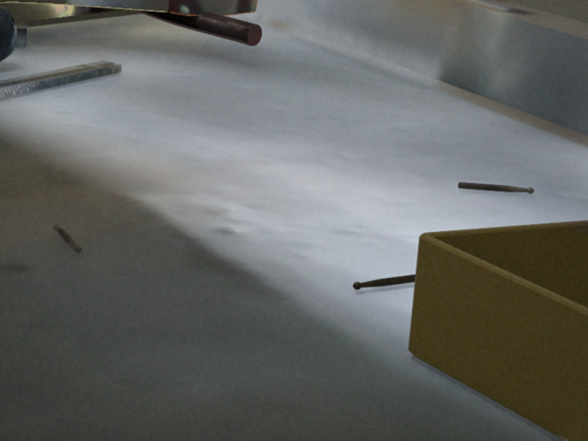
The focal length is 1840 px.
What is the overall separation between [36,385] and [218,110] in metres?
0.291

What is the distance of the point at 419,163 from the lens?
57.6 cm

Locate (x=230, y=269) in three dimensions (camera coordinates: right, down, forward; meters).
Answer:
(-0.015, 0.012, 0.442)

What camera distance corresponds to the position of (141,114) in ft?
2.026

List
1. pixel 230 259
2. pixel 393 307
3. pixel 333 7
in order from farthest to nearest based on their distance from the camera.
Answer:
pixel 333 7, pixel 230 259, pixel 393 307

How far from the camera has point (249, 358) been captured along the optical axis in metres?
0.379

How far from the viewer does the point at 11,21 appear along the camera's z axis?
67.4 cm

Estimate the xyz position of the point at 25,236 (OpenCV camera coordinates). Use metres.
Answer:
(-0.067, 0.004, 0.456)

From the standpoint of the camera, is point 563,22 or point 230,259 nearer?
point 230,259

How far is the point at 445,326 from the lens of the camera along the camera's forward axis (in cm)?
37.4

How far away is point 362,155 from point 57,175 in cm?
10.7

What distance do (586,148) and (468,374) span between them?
0.266m

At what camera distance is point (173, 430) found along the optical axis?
13.21 inches

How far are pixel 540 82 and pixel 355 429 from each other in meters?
0.330

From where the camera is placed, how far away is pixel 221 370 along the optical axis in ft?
1.213

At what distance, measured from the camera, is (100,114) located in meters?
0.612

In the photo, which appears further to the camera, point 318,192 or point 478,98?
point 478,98
